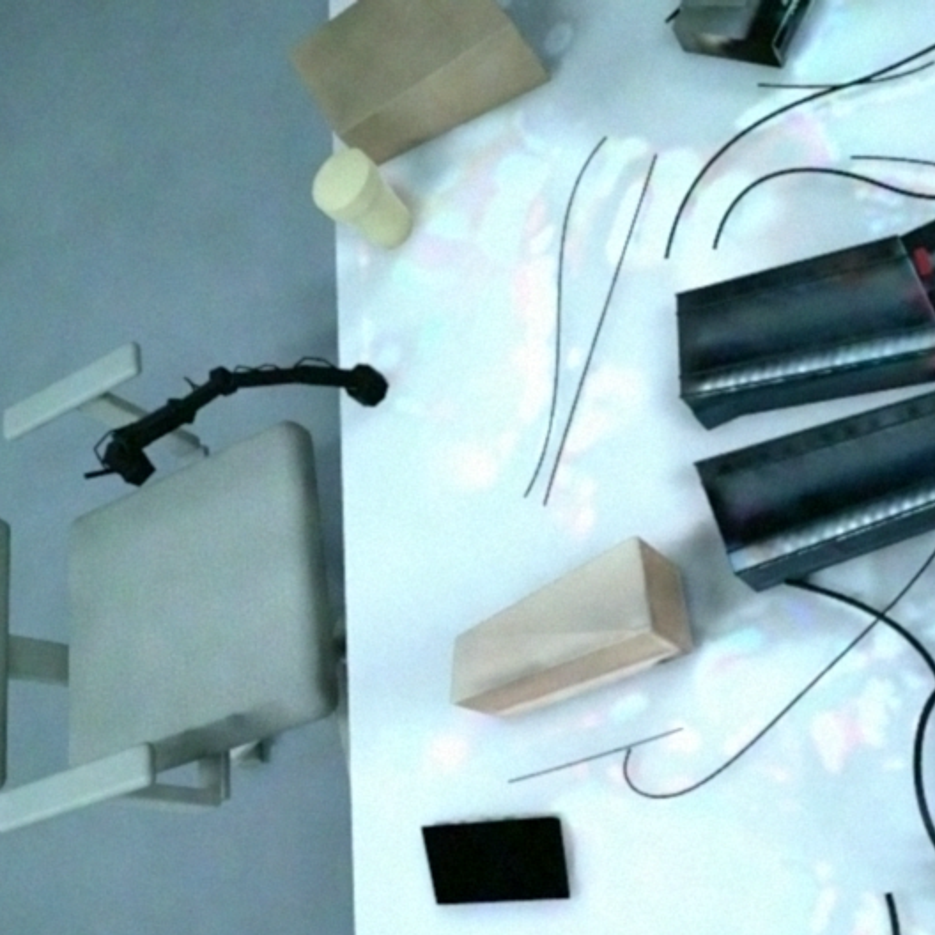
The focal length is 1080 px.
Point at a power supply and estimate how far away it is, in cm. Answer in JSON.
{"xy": [790, 525], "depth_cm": 88.2}
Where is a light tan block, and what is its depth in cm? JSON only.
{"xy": [611, 595], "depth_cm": 89.4}
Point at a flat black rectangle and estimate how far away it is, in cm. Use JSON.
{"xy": [526, 872], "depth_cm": 95.7}
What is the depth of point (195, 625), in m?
1.56
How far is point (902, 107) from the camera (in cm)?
100.0
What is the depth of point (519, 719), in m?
1.02
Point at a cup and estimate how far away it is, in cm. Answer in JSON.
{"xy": [369, 200], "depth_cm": 117.5}
